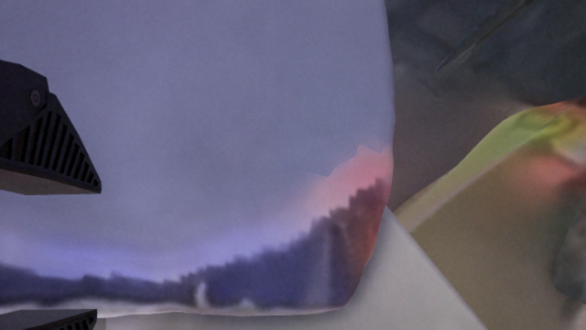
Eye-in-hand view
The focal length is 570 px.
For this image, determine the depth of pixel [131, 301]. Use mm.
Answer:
Around 242 millimeters.
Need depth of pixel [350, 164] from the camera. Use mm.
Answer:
Somewhere near 274 millimeters.
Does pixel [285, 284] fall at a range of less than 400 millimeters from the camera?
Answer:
Yes.
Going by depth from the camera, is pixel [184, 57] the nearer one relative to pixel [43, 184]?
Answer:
No.
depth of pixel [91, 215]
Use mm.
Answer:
Estimated at 246 millimeters.
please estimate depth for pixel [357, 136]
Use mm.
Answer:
Roughly 280 millimeters from the viewpoint.
